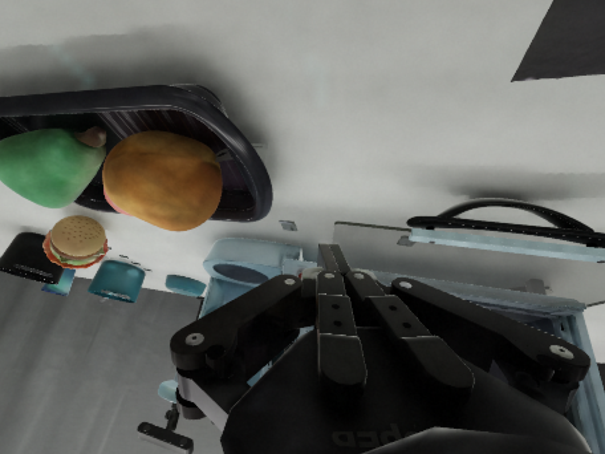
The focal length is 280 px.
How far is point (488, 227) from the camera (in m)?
0.202
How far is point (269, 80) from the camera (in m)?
0.167
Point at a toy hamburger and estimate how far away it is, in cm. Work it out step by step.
Position in the image: (67, 250)
Edge pixels: (64, 217), (86, 267)
Size in pixels = √((86 - 64)² + (267 - 217)²) = 55 px
Physical size ≈ 8.2 cm
Distance from the camera = focal length × physical size / size in pixels = 280 × 8.2 / 55 = 41.7 cm
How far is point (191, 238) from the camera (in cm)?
44.6
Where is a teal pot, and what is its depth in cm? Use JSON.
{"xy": [132, 279], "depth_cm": 68.8}
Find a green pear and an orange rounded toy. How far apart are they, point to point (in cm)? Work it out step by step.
Green pear: at (27, 163), depth ≈ 21.9 cm
Orange rounded toy: at (185, 191), depth ≈ 19.6 cm
Gap in the image plane ≈ 13.2 cm
Depth gap = 21.9 - 19.6 = 2.3 cm
Distance = √(gap in the image plane² + depth gap²) = √(13.2² + 2.3²) = 13.4 cm
